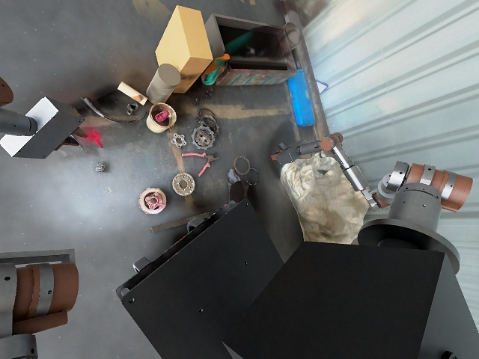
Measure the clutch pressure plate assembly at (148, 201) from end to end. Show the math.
Actual span ≈ 10.5 cm
Edge pixels: (139, 201), (165, 201)
Span in pixels = 165 − 139 = 26 px
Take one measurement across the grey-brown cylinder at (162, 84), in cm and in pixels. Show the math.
Actual span ≈ 9.2 cm
Edge pixels: (152, 79), (173, 90)
Span in pixels = √((173 − 152)² + (90 − 79)²) = 24 px
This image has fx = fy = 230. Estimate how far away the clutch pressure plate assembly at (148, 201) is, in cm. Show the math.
Distance from the camera = focal length × actual span / span in pixels = 230 × 10.5 / 26 = 92.9 cm
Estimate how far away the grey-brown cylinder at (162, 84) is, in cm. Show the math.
Distance from the camera = focal length × actual span / span in pixels = 230 × 9.2 / 24 = 88.2 cm
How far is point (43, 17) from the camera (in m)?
0.877
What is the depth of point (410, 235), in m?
0.444
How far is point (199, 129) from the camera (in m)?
1.151
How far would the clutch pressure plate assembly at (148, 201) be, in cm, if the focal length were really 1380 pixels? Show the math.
Distance from the camera = focal length × actual span / span in pixels = 1380 × 10.5 / 26 = 557.3 cm
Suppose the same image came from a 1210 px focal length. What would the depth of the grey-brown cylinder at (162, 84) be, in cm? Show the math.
Distance from the camera = focal length × actual span / span in pixels = 1210 × 9.2 / 24 = 463.8 cm
